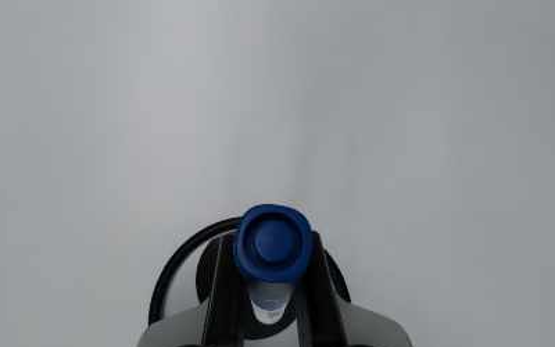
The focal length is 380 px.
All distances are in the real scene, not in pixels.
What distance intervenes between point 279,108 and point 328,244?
4.15 inches

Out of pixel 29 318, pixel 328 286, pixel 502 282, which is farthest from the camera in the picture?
pixel 502 282

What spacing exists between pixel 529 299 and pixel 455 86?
0.160 m

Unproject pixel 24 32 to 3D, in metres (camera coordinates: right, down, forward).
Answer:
(-0.195, -0.108, 0.276)

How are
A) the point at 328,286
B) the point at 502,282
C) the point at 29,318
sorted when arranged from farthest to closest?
the point at 502,282
the point at 29,318
the point at 328,286

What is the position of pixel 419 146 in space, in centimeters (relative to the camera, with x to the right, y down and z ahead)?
(10.6, -2.1, 28.7)

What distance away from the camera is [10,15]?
27.6 cm

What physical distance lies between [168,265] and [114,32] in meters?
0.200

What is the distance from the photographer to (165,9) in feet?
0.931

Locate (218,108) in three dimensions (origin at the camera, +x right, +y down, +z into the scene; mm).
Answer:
(-45, -49, 280)

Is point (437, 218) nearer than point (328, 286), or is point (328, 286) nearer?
point (328, 286)

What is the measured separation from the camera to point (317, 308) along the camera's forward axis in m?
0.077

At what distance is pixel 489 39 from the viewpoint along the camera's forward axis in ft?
0.977

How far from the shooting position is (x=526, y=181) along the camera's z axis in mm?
290

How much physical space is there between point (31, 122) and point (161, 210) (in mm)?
118

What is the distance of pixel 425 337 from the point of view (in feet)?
0.906

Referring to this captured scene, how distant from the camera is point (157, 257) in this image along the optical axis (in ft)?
0.882

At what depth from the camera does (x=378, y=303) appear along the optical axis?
276 mm

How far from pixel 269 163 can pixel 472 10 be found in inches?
8.00

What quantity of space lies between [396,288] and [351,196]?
0.230 feet

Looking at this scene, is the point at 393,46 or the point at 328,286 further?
the point at 393,46

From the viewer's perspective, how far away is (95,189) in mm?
270

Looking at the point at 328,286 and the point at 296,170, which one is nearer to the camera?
the point at 328,286
